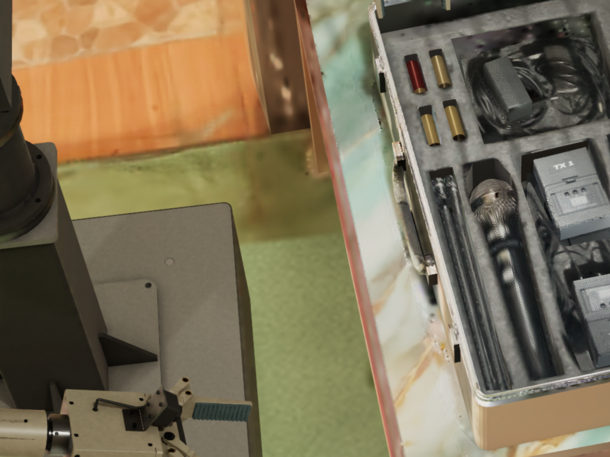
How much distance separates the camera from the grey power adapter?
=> About 1.97 m.
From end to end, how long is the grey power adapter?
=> About 0.07 m.
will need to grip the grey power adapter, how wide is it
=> About 0.03 m.
